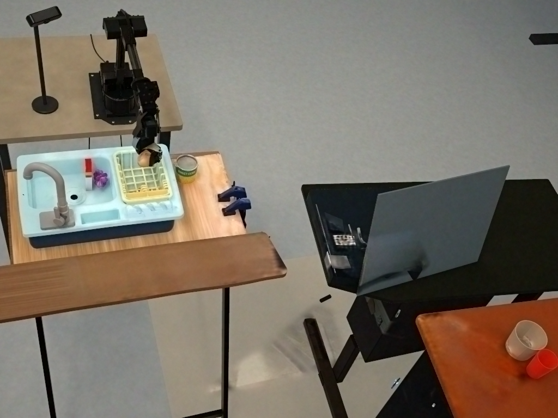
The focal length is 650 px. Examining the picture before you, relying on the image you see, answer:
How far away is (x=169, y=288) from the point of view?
147.9cm

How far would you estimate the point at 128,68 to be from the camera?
2.028 meters

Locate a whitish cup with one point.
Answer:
(525, 330)

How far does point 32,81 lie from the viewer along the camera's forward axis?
200.2 centimetres

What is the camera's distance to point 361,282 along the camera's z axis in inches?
69.48

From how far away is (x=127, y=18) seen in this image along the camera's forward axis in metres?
1.617

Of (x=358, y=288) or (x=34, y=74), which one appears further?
(x=34, y=74)

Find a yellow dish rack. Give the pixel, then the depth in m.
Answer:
(161, 194), 1.681 m

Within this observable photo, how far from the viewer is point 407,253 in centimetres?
178.3

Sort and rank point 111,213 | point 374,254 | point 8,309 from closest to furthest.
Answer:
1. point 8,309
2. point 111,213
3. point 374,254

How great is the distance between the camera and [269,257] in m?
1.585

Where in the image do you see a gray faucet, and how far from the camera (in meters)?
(59, 214), 1.504 meters

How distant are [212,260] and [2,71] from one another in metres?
0.999

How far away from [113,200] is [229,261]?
13.35 inches

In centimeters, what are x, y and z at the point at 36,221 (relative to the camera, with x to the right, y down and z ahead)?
(-57.8, 2.9, 154.6)

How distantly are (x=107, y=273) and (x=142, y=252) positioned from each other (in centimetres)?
9.8

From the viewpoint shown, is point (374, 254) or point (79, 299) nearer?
point (79, 299)

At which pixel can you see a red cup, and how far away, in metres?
(548, 362), 1.632 metres

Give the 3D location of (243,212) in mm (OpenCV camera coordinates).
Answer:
(-99, 10, 1798)

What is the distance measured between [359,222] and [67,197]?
820mm

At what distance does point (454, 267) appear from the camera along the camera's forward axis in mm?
1916
